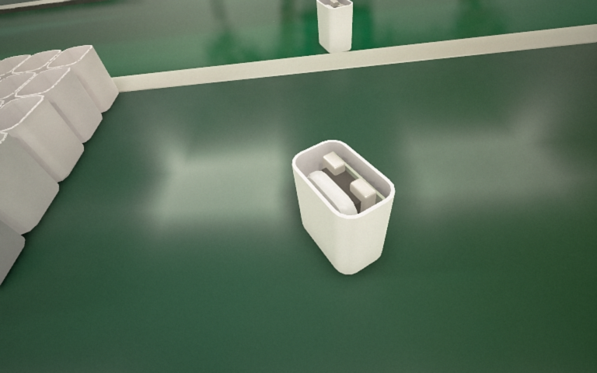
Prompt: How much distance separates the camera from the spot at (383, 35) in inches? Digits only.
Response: 13.6

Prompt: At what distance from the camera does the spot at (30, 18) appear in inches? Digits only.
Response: 23.1

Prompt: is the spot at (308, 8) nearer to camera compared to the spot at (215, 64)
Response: no

